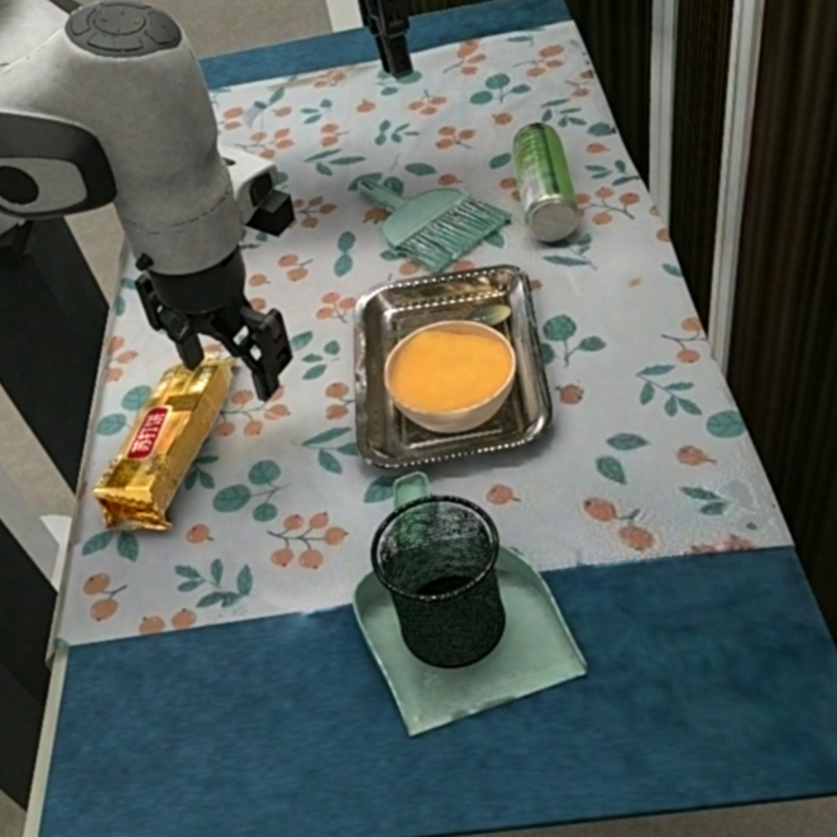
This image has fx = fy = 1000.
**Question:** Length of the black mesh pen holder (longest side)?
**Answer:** The estimate for the length of the black mesh pen holder is 13.2cm.

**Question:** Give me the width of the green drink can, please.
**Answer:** Measured across, the green drink can comes to 5.6cm.

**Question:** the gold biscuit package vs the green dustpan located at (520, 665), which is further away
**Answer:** Between the gold biscuit package and the green dustpan located at (520, 665), the greater distance from the camera belongs to the gold biscuit package.

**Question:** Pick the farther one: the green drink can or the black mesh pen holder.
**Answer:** As for the green drink can and the black mesh pen holder, the farther away is the green drink can.

